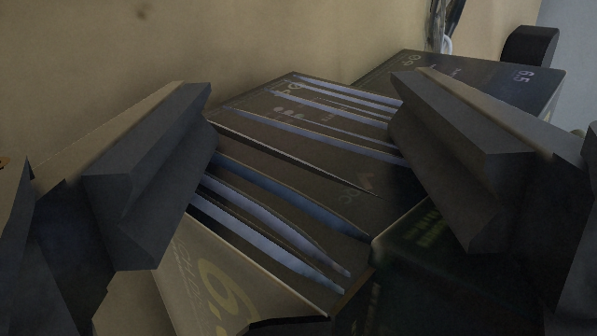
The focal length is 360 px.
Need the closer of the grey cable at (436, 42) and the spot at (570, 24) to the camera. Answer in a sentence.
The closer one is the grey cable at (436, 42).

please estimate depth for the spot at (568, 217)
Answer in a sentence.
It's 4.9 cm away.

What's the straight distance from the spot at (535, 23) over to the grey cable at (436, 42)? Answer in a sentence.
That's roughly 39.8 cm.

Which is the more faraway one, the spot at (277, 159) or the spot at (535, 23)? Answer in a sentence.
The spot at (535, 23) is further away.

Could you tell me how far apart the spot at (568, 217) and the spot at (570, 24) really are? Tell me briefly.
Estimated: 62.0 cm.

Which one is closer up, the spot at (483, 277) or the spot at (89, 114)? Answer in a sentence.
I'd say the spot at (483, 277).

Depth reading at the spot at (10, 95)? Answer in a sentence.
It's about 9.6 cm away.

